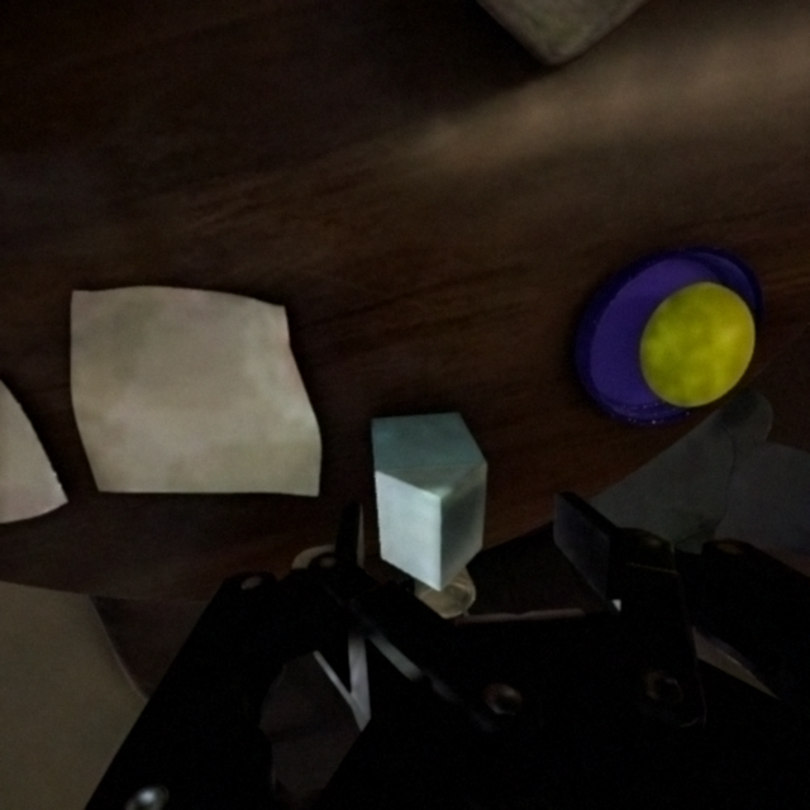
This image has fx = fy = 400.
Say which is nearer to the lens: the small carton at pixel (443, 465) or the paper napkin at pixel (222, 420).
=> the small carton
What's the span of the small carton at pixel (443, 465) along its longest direction? Report lengths in inches. No need to be exact.
=> 3 inches
Could you tell me how far apart the yellow lemon at pixel (690, 342) and the small carton at pixel (443, 465) really are? Report lengths in inches. No need to be exact.
=> 5 inches
need width of the small carton at pixel (443, 465)
Report lengths in inches. No need to be exact.
=> 2 inches
